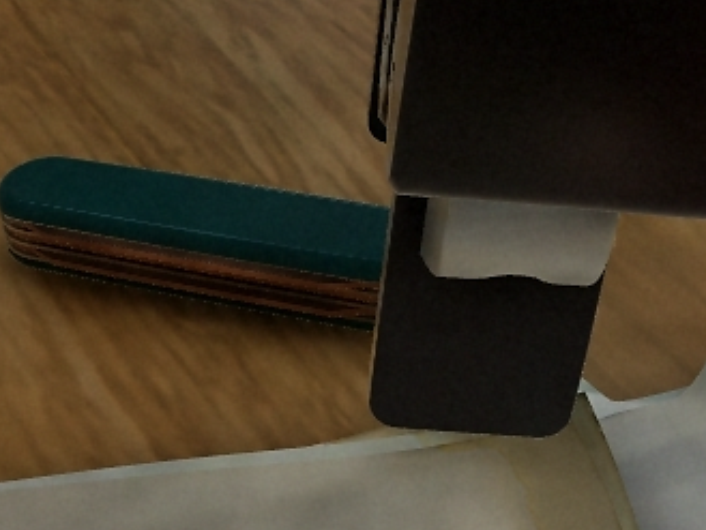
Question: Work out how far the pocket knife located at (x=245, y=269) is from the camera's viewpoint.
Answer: 0.279 meters

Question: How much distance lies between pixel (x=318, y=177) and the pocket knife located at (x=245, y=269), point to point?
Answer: 0.050 meters

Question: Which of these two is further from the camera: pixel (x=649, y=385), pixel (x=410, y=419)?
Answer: pixel (x=649, y=385)

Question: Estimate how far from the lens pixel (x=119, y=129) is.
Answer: 0.347 meters

